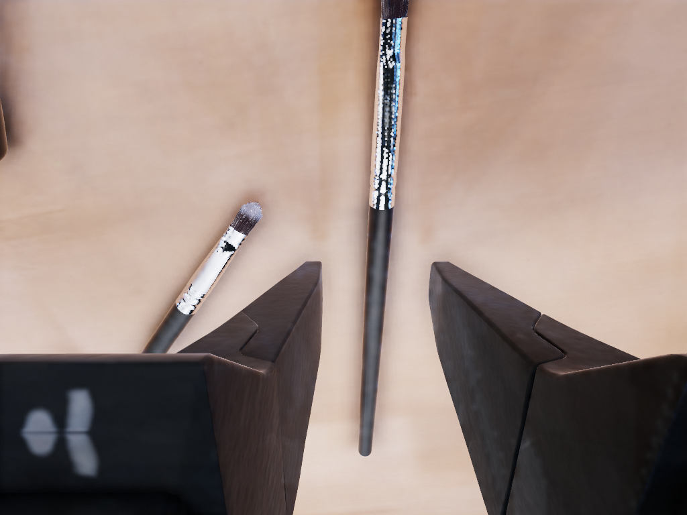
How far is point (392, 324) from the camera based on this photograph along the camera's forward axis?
0.439ft

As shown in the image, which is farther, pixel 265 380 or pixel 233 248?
pixel 233 248

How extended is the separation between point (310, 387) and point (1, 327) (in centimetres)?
10.5

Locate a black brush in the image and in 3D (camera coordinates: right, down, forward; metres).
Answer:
[382, 127], at (0.008, -0.027, 0.094)

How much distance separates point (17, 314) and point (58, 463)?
11.5cm

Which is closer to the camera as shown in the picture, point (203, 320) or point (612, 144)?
point (612, 144)

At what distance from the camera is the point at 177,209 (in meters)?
0.111

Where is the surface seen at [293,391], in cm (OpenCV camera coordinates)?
(-0.8, 2.2, 7.3)

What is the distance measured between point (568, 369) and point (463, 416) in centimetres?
3.5

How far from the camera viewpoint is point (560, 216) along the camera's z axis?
0.368 feet

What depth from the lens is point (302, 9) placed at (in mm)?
86

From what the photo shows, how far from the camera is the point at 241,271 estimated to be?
123 millimetres

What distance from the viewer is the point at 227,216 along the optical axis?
112 millimetres

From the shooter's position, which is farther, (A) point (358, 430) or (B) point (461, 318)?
(A) point (358, 430)

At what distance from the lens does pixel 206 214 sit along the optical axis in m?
0.112

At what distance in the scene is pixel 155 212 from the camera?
4.40 inches

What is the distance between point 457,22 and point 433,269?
5.1 cm

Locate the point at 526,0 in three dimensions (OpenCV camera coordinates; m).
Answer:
(0.034, -0.048, 0.085)
